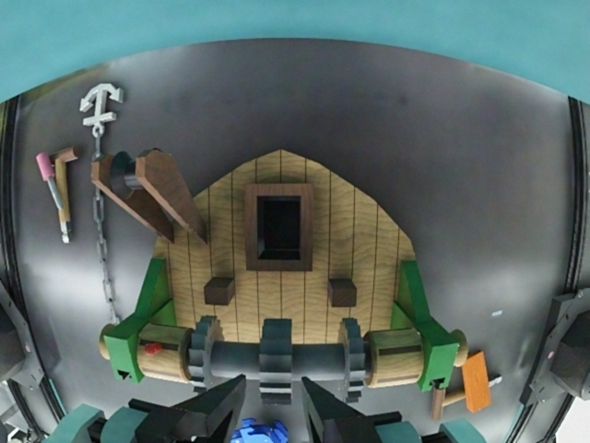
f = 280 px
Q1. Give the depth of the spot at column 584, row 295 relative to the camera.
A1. 25 centimeters

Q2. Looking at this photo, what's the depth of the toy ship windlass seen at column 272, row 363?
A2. 16 centimeters

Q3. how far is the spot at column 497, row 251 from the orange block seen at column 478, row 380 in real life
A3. 17 centimeters

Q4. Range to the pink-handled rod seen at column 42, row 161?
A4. 24 centimeters

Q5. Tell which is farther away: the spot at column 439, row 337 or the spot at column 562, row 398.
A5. The spot at column 562, row 398

